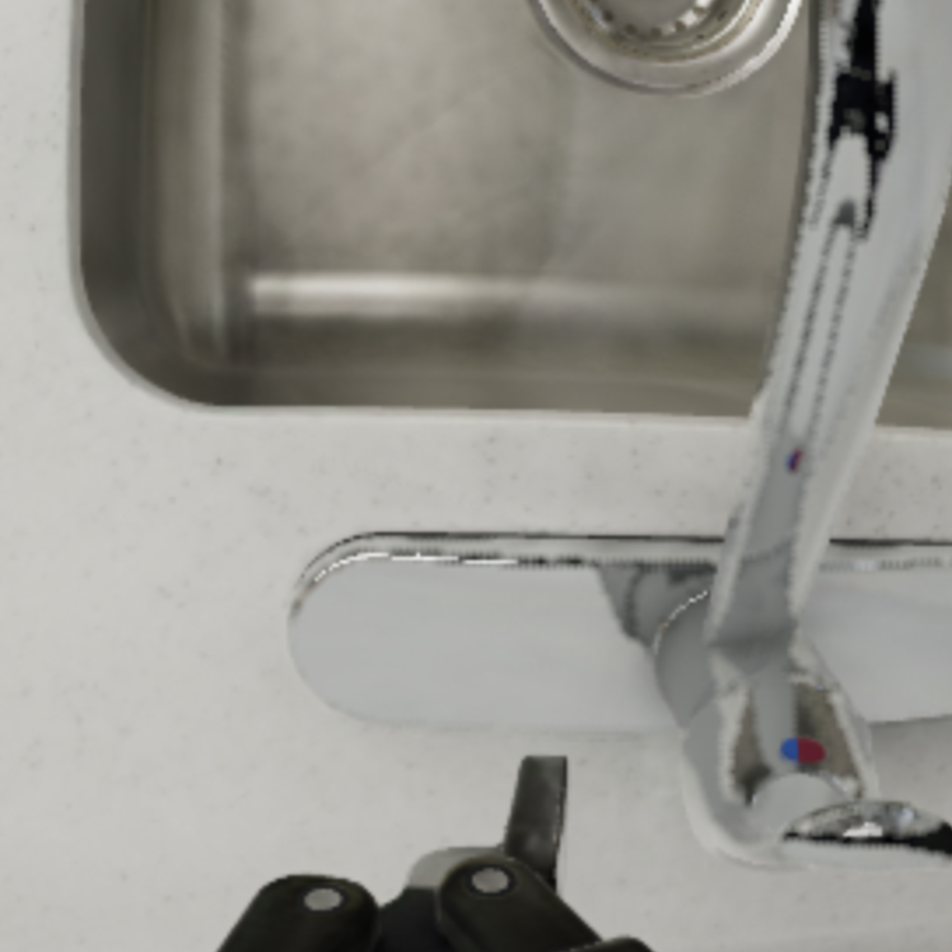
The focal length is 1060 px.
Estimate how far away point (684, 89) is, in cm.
40.0
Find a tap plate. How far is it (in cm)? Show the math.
Pixel: (533, 642)
Edge pixels: (287, 631), (658, 631)
Size in the image = 658 - 287 = 371 px
Actual size ≈ 10.6 cm
Depth = focal length × actual size / size in the image = 1060 × 10.6 / 371 = 30.3 cm
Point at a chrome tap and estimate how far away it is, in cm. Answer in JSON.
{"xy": [894, 148], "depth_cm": 14.2}
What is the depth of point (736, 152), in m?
0.411
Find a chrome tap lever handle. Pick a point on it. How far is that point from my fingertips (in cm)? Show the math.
Where the fingertips would meet: pixel (779, 790), depth ≈ 16.9 cm
Chrome tap lever handle: pixel (743, 761), depth ≈ 22.3 cm
Forward = object depth - fingertip depth = 22.3 - 16.9 = 5.4 cm
Right of the fingertips ≈ 0.3 cm
Down from the fingertips ≈ 0.5 cm
Total distance = √(forward² + right² + down²) = √(5.4² + 0.3² + 0.5²) = 5.4 cm
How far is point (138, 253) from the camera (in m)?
0.353
